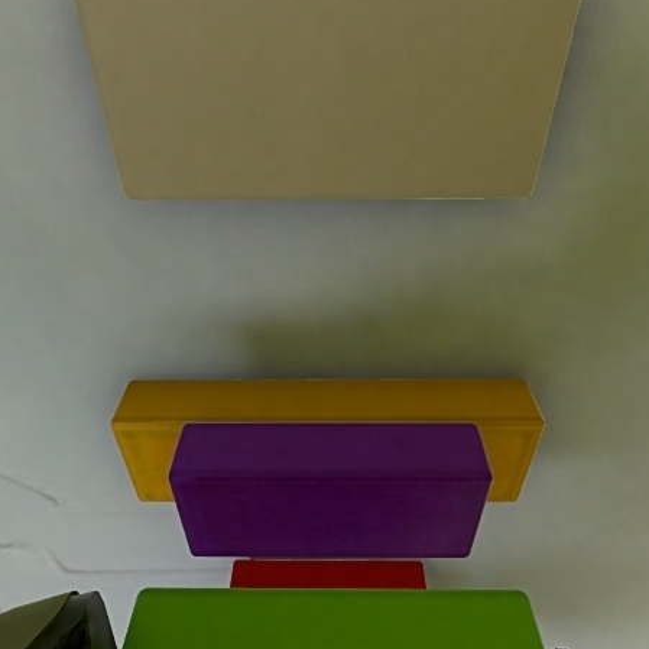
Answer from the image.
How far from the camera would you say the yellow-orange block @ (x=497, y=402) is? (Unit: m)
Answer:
I'd say 0.108 m.
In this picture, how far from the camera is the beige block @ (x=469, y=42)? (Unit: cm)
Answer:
Estimated at 5.7 cm.
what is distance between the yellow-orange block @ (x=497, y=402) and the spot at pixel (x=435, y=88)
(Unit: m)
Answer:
That's roughly 0.070 m.
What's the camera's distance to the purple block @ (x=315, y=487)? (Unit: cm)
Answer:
Looks like 9.6 cm.
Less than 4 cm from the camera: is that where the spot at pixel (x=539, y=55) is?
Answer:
No.
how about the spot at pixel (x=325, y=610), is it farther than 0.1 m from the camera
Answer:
No.
